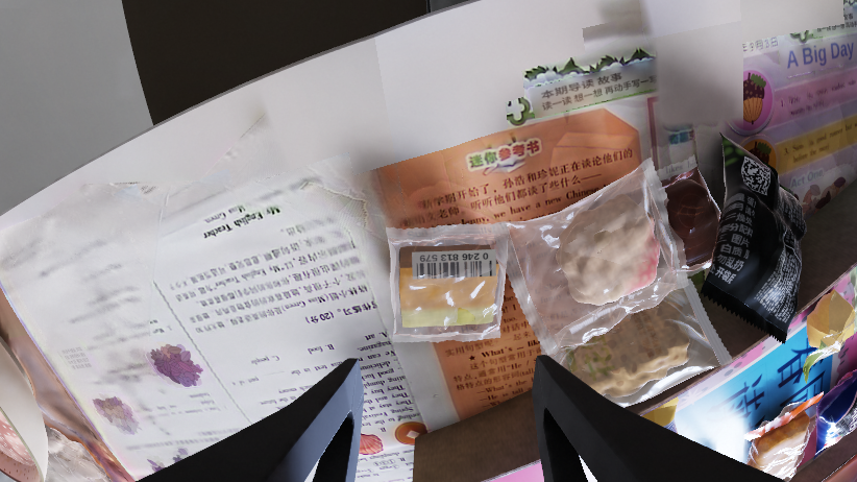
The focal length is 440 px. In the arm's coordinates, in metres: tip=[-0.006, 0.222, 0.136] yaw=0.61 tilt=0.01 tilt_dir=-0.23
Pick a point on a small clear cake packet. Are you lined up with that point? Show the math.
Small clear cake packet: at (425, 271)
Spot straight below the gripper: (445, 300)
Gap right in the image: about -0.006 m
Gap up in the image: about 0.014 m
Image right, in the arm's axes = (cos(yaw), sin(yaw)) = (cos(0.61), sin(0.61)) = (0.820, 0.573)
Image up, in the arm's axes = (-sin(yaw), cos(yaw)) = (-0.573, 0.820)
Move = gap right * image right + gap up * image up = -0.006 * (0.820, 0.573) + 0.014 * (-0.573, 0.820) = (-0.013, 0.008) m
New position = tip + move = (-0.006, 0.222) + (-0.013, 0.008) = (-0.019, 0.230) m
Length of the move = sqrt((-0.013)^2 + 0.008^2) = 0.015 m
Lined up (within 0.02 m)? 0.015 < 0.02, so yes
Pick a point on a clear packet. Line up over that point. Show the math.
Clear packet: at (593, 274)
Spot straight below the gripper: (445, 300)
Gap right in the image: about 0.048 m
Gap up in the image: about 0.013 m
Image right, in the arm's axes = (cos(yaw), sin(yaw)) = (cos(0.61), sin(0.61)) = (0.820, 0.573)
Image up, in the arm's axes = (-sin(yaw), cos(yaw)) = (-0.573, 0.820)
Move = gap right * image right + gap up * image up = 0.048 * (0.820, 0.573) + 0.013 * (-0.573, 0.820) = (0.032, 0.038) m
New position = tip + move = (-0.006, 0.222) + (0.032, 0.038) = (0.026, 0.260) m
Length of the move = sqrt(0.032^2 + 0.038^2) = 0.050 m
Lined up before moving (within 0.02 m)? 0.050 >= 0.02, so no
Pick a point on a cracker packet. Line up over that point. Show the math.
Cracker packet: at (770, 455)
Spot straight below the gripper: (445, 300)
Gap right in the image: about 0.196 m
Gap up in the image: about -0.130 m
Image right, in the arm's axes = (cos(yaw), sin(yaw)) = (cos(0.61), sin(0.61)) = (0.820, 0.573)
Image up, in the arm's axes = (-sin(yaw), cos(yaw)) = (-0.573, 0.820)
Move = gap right * image right + gap up * image up = 0.196 * (0.820, 0.573) + (-0.130) * (-0.573, 0.820) = (0.235, 0.006) m
New position = tip + move = (-0.006, 0.222) + (0.235, 0.006) = (0.229, 0.228) m
Length of the move = sqrt(0.235^2 + 0.006^2) = 0.235 m
Lined up before moving (within 0.02 m)? 0.235 >= 0.02, so no
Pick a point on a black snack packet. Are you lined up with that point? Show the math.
Black snack packet: at (775, 234)
Spot straight below the gripper: (445, 300)
Gap right in the image: about 0.118 m
Gap up in the image: about 0.026 m
Image right, in the arm's axes = (cos(yaw), sin(yaw)) = (cos(0.61), sin(0.61)) = (0.820, 0.573)
Image up, in the arm's axes = (-sin(yaw), cos(yaw)) = (-0.573, 0.820)
Move = gap right * image right + gap up * image up = 0.118 * (0.820, 0.573) + 0.026 * (-0.573, 0.820) = (0.082, 0.089) m
New position = tip + move = (-0.006, 0.222) + (0.082, 0.089) = (0.076, 0.311) m
Length of the move = sqrt(0.082^2 + 0.089^2) = 0.121 m
Lined up (within 0.02 m)? 0.121 >= 0.02, so no
